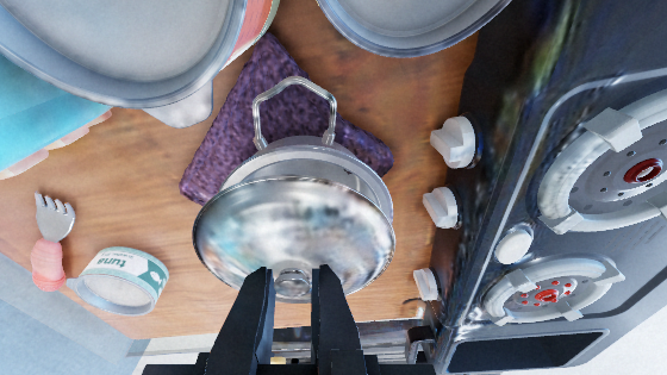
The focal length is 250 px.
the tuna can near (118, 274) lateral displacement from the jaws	14.7 centimeters to the left
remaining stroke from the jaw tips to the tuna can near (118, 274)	5.1 centimeters
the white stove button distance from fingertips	13.6 centimeters
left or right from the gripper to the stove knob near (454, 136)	right
